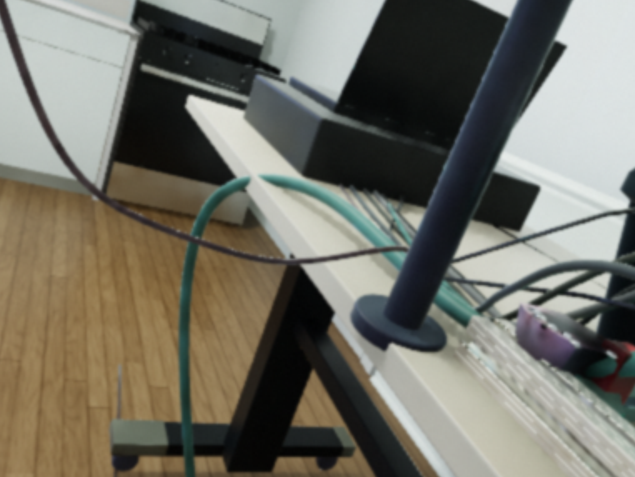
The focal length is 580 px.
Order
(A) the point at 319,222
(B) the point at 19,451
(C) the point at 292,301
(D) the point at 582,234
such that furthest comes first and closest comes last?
1. (D) the point at 582,234
2. (B) the point at 19,451
3. (C) the point at 292,301
4. (A) the point at 319,222

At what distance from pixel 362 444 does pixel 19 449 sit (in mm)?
869

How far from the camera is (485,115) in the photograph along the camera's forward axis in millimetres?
402

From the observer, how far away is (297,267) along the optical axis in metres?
1.197

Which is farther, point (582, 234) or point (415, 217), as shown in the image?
point (582, 234)

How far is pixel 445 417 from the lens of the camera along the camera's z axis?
0.365 metres

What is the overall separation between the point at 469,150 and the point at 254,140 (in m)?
0.612

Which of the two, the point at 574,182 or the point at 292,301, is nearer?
the point at 292,301

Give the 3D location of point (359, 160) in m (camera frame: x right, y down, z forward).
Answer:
(0.062, -0.114, 0.864)

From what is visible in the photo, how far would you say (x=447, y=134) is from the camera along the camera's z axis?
1.014 meters

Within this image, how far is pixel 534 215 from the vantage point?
1.681 metres

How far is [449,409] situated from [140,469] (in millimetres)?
1238

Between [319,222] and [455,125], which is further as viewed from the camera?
[455,125]

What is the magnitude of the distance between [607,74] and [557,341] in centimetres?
141.0

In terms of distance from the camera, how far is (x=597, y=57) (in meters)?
1.592

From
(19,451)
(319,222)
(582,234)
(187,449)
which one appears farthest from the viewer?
(582,234)

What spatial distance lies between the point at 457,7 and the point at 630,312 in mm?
548

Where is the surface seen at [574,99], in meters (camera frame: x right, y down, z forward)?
(0.723, -0.392, 1.636)

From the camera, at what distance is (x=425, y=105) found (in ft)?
3.173

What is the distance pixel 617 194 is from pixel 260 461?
1.092m

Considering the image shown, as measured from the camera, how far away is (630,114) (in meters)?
1.466

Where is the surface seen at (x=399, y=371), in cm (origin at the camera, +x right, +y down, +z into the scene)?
(5.9, 9.5, 41.6)

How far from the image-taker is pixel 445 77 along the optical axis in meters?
0.943
